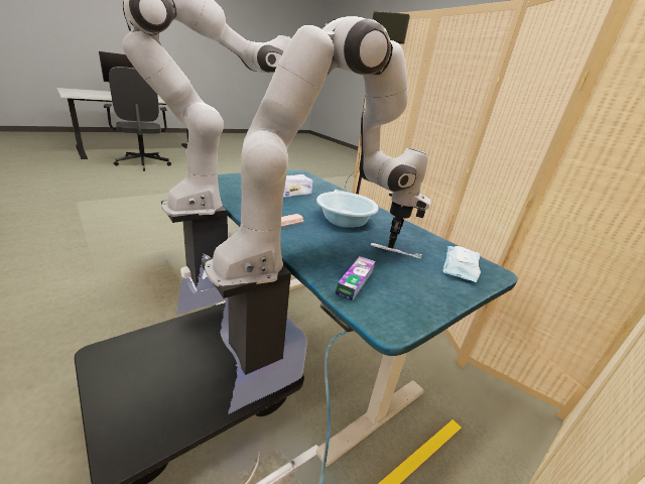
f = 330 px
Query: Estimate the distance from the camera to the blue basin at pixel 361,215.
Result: 1.27 m
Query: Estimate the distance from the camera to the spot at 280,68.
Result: 0.72 m
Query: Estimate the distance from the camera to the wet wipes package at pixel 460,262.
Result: 1.09 m
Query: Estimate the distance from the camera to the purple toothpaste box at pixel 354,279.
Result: 0.92 m
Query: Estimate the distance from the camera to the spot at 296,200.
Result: 1.55 m
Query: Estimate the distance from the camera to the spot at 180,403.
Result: 1.16 m
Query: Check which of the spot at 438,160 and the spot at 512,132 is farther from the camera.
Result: the spot at 438,160
